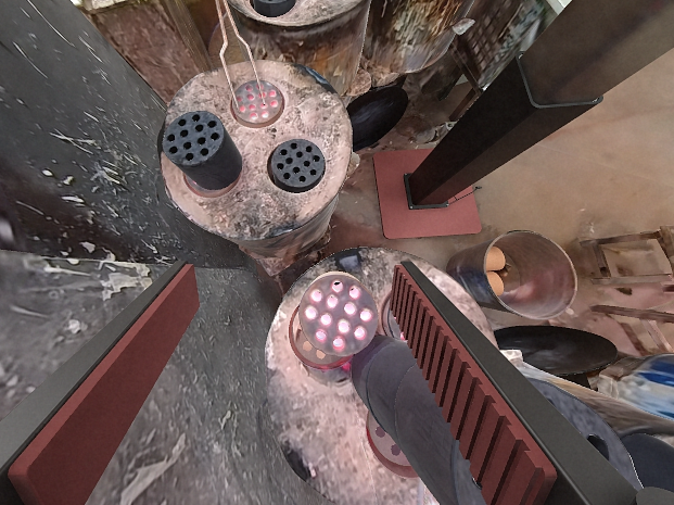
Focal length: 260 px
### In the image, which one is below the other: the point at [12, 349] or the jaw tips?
the point at [12, 349]

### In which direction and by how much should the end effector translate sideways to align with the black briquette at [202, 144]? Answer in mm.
149 mm to the left

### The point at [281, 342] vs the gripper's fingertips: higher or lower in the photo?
lower

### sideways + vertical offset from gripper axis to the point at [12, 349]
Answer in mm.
251 mm to the left and 118 mm down

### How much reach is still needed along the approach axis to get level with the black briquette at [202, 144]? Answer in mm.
303 mm

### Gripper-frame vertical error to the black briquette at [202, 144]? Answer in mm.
43 mm up

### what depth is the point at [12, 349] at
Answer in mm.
226 mm

